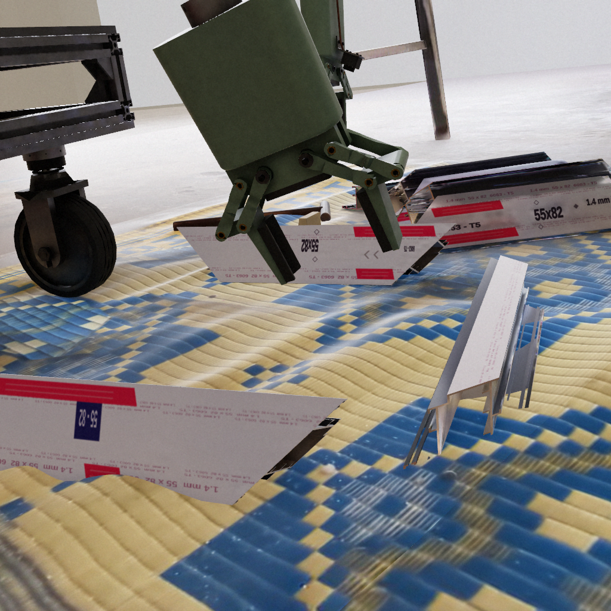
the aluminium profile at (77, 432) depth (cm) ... 56.9
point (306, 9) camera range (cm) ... 99.2
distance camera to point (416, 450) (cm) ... 55.0
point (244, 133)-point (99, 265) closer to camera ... point (244, 133)
